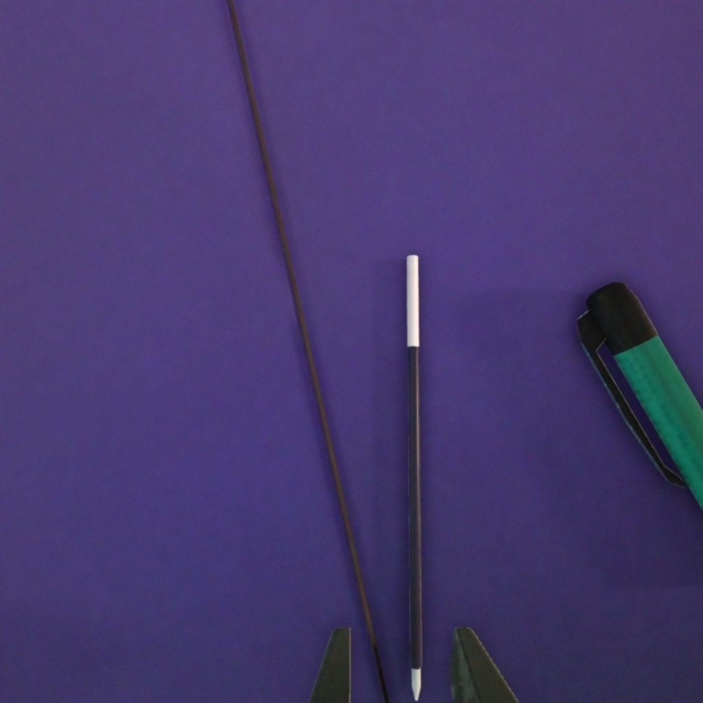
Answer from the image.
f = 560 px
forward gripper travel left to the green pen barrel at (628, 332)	49 mm
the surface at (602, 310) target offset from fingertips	Right: 52 mm, up: 51 mm, forward: 54 mm
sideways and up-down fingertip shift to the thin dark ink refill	Right: 6 mm, up: 11 mm
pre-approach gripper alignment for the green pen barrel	Right: 57 mm, up: 47 mm
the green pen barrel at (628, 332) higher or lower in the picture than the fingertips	Higher
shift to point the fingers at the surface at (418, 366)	Right: 7 mm, up: 36 mm
